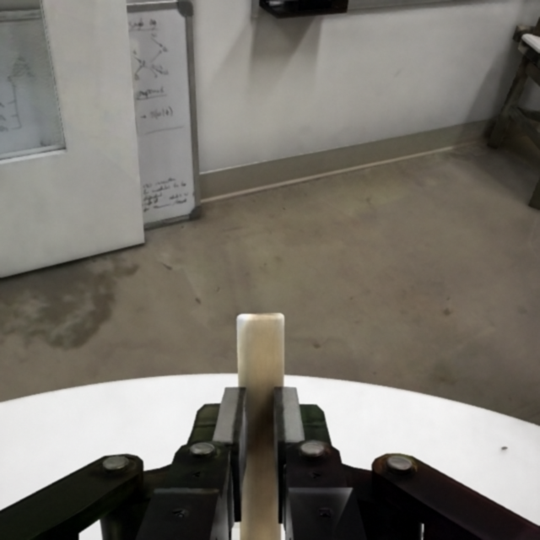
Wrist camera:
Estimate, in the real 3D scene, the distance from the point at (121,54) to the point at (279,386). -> Approximately 127 cm.
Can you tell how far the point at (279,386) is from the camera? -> Approximately 17 cm.
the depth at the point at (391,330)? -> Approximately 145 cm.
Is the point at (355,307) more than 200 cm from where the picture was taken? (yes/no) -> No.
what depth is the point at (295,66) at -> Approximately 168 cm.
